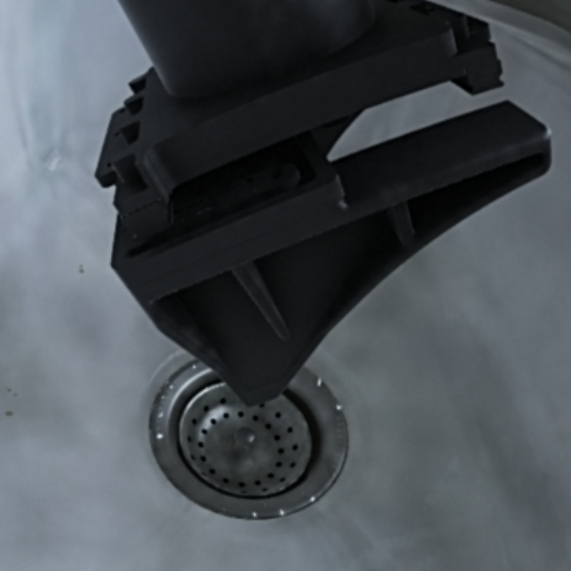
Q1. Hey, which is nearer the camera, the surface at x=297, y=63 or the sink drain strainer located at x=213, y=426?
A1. The surface at x=297, y=63

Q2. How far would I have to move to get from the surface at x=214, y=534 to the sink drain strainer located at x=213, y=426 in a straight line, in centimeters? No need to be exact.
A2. 9cm

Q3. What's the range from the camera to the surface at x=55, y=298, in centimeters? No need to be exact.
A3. 31cm

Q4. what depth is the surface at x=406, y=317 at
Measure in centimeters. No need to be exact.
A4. 35cm

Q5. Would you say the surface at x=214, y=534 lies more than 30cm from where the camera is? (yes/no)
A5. No

